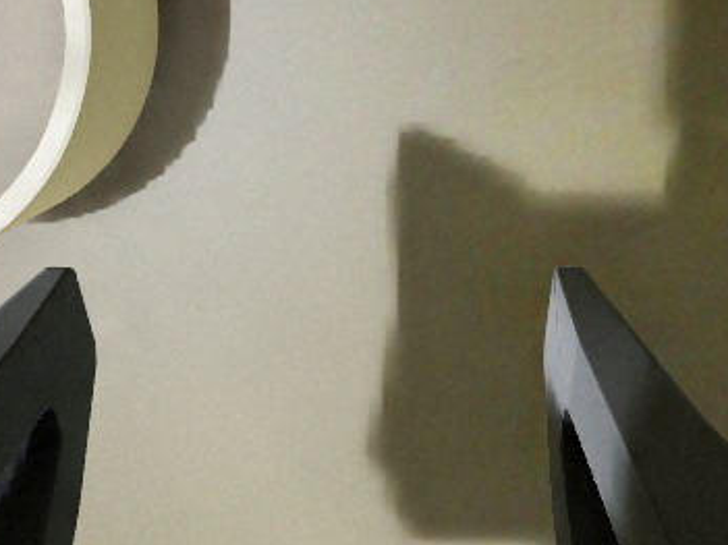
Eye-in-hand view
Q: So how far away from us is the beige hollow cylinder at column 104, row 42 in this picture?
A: The beige hollow cylinder at column 104, row 42 sits about 186 mm away.
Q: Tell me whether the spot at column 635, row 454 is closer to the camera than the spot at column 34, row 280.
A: yes
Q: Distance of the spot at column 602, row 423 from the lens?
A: Close to 93 mm.
